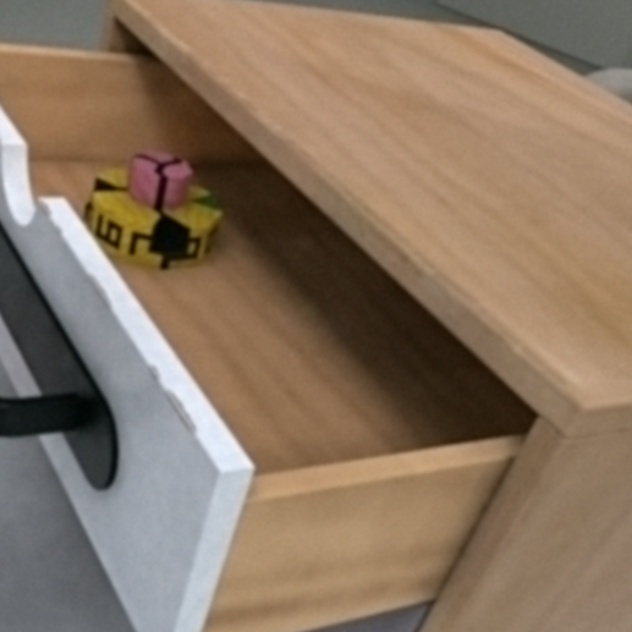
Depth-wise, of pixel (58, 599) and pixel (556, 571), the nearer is pixel (556, 571).
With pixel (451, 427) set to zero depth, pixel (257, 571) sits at -0.138 meters.
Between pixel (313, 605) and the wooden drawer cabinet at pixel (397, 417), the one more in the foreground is pixel (313, 605).
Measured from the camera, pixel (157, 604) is 0.246 meters away.
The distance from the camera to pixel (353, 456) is 0.345 meters.
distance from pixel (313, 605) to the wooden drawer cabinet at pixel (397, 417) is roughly 0.121 meters
